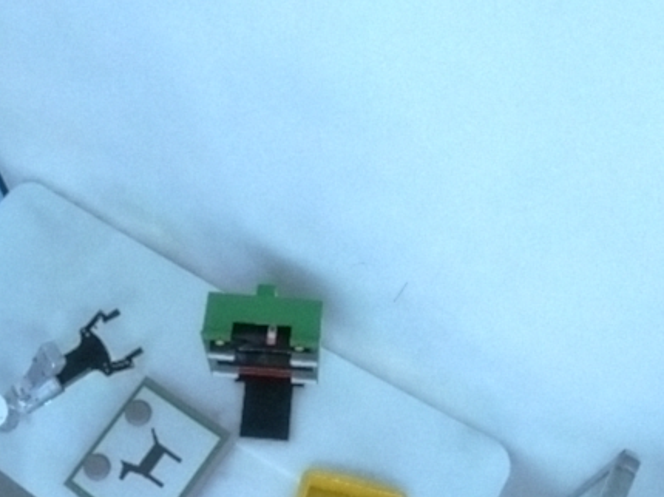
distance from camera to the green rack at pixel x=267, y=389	1.41 metres
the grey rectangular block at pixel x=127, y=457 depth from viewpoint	1.28 metres
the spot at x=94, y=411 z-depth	1.39 metres
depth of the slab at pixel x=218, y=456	1.31 metres
